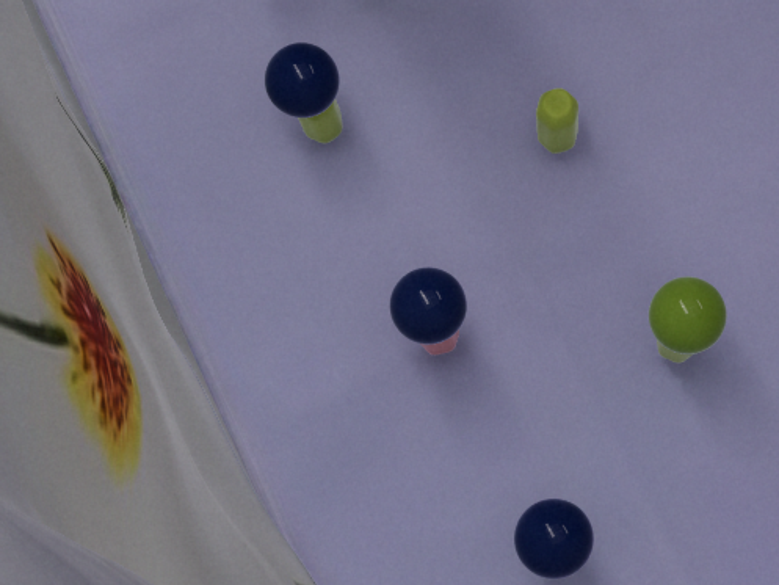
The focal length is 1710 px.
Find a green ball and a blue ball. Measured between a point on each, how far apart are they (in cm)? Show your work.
Green ball: at (674, 309), depth ≈ 75.1 cm
Blue ball: at (428, 306), depth ≈ 75.5 cm
Gap across the image ≈ 10.8 cm
Depth gap = 75.5 - 75.1 = 0.4 cm
Total distance = √(gap across the image² + depth gap²) = √(10.8² + 0.4²) = 10.8 cm
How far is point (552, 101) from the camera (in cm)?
81.2
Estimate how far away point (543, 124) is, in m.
0.820
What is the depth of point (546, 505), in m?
0.739
